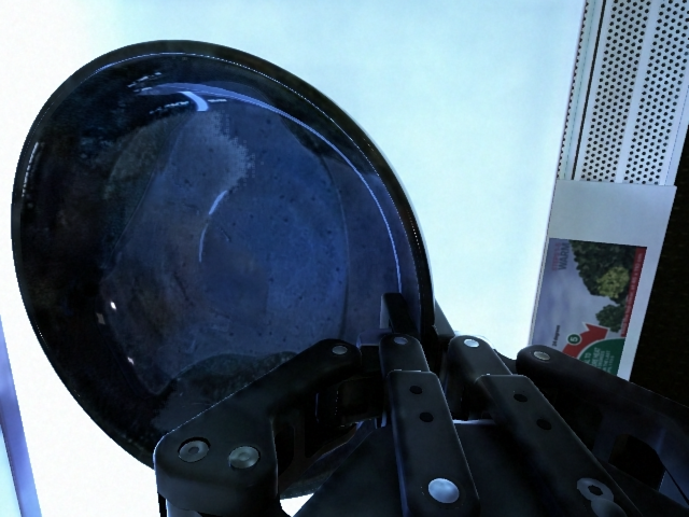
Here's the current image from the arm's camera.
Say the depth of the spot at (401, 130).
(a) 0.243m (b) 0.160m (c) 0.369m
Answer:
a
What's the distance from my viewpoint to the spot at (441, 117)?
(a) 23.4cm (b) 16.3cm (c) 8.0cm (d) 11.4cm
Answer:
a
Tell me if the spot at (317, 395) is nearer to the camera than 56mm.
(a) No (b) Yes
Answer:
a
